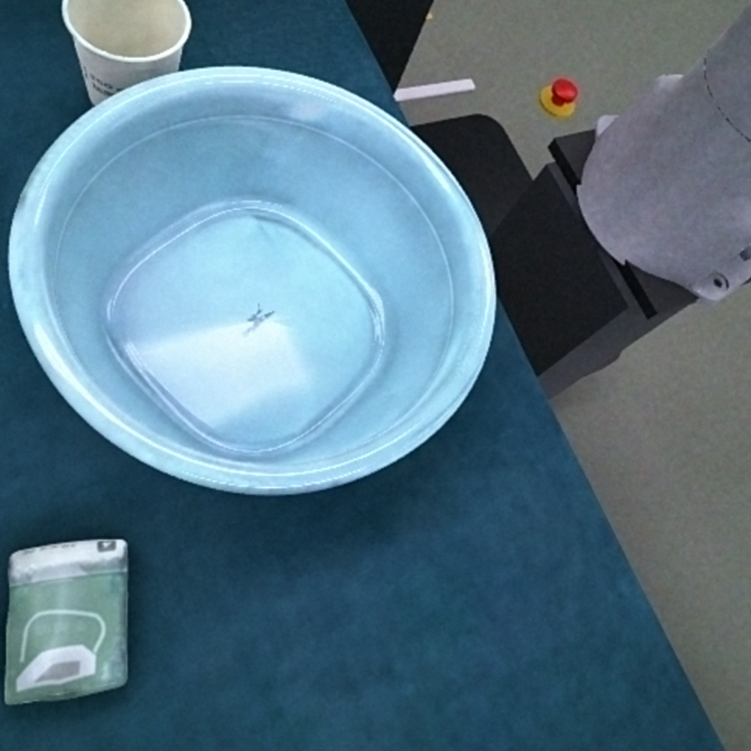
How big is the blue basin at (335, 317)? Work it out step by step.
Actual size ≈ 25.3 cm
Opposite edges: (86, 113), (417, 445)
Size in the image = sqrt((417 - 86)^2 + (445 - 113)^2) = 469 px
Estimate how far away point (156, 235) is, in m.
0.479
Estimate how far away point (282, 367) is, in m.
0.469
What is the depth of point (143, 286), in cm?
46.6
